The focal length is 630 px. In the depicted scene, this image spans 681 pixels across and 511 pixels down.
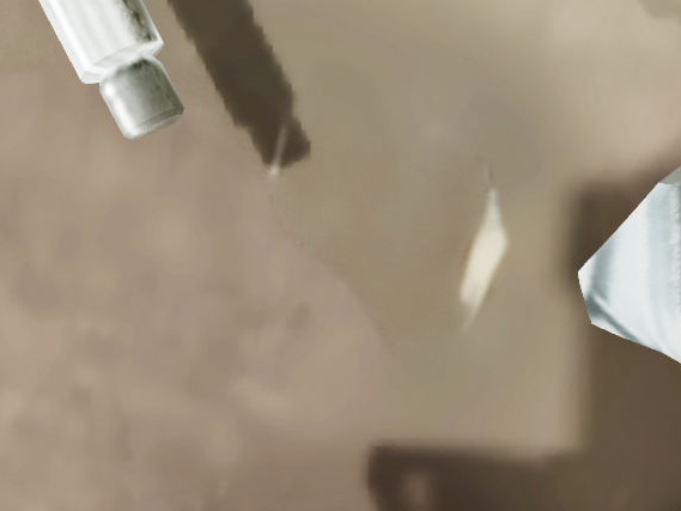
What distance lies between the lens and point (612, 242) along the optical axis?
14.1cm

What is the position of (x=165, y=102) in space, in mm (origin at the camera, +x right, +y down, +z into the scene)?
(-30, -27, 110)

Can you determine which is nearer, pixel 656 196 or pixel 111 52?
pixel 111 52

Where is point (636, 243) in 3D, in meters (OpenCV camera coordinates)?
(0.062, -0.003, 0.134)

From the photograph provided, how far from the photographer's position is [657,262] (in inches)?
4.87

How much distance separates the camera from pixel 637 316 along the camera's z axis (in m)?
0.126

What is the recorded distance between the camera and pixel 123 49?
10.6 cm

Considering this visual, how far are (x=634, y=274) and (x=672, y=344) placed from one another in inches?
0.64

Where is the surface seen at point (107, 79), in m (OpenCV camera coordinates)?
(-0.040, -0.030, 0.108)

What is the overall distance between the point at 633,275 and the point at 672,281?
0.011 m

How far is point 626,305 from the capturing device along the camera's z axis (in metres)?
0.128

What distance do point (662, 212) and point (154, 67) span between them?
10.5 centimetres

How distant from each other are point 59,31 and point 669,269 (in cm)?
11.7

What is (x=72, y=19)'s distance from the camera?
0.104 meters

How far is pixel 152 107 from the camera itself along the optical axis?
0.108 metres

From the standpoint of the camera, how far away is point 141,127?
0.359 feet

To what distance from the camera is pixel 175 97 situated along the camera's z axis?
0.367 feet

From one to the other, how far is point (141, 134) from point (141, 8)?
0.070 ft

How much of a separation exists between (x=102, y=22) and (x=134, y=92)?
0.012 metres

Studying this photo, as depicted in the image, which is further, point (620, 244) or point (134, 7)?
point (620, 244)

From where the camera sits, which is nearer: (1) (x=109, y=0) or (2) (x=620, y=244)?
(1) (x=109, y=0)
